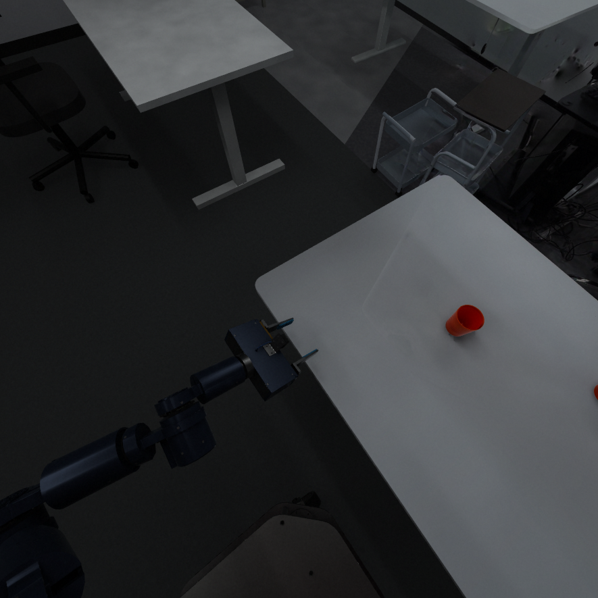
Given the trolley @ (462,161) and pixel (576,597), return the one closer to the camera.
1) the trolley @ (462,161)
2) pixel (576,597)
2)
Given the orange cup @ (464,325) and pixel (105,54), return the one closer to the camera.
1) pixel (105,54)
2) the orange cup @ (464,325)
2)
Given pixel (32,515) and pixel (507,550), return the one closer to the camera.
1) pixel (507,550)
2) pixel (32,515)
2)
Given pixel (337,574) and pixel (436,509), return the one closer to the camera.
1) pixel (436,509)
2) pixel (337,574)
1)
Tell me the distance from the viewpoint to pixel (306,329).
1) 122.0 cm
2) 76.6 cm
2)
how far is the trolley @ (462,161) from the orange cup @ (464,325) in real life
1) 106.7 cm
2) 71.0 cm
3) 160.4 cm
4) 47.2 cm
1)
